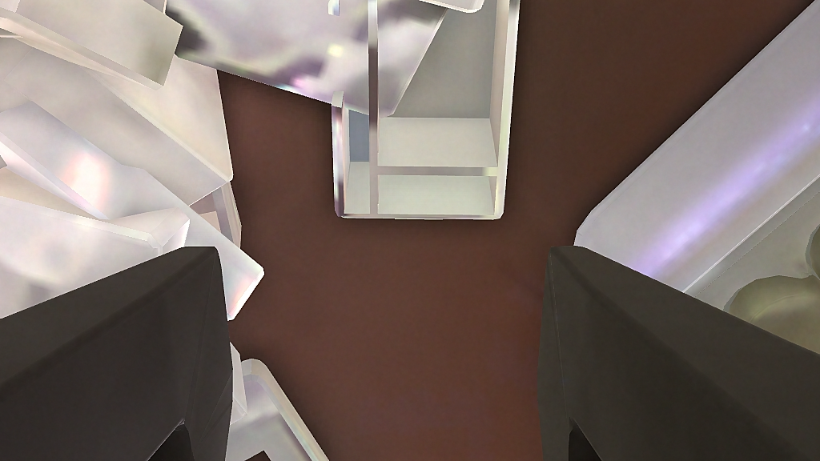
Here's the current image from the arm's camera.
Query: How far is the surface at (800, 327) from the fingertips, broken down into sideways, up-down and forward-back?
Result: 0.04 m right / 0.01 m down / 0.02 m forward.
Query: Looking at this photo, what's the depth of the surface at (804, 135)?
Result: About 0.09 m.
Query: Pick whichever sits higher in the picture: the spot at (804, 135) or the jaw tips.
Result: The spot at (804, 135).
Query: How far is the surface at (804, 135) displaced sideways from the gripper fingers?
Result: 0.04 m right.
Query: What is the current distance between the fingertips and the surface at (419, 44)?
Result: About 0.03 m.
